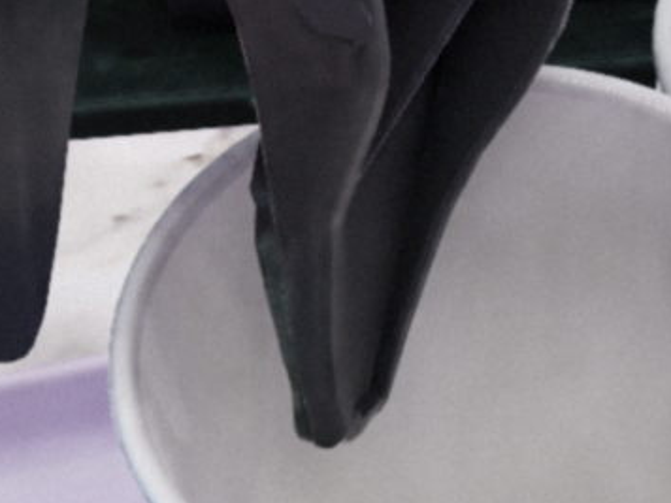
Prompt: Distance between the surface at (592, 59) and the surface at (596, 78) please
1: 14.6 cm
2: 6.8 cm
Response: 1

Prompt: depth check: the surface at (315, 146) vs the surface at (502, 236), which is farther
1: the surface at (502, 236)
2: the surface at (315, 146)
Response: 1

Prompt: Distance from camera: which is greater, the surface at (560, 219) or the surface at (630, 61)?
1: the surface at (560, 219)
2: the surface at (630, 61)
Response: 2

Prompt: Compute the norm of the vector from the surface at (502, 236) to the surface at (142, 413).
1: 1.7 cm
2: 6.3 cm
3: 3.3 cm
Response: 2

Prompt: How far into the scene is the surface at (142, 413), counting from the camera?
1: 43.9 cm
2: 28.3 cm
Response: 1

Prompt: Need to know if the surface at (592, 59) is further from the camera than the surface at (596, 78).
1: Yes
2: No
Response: 1

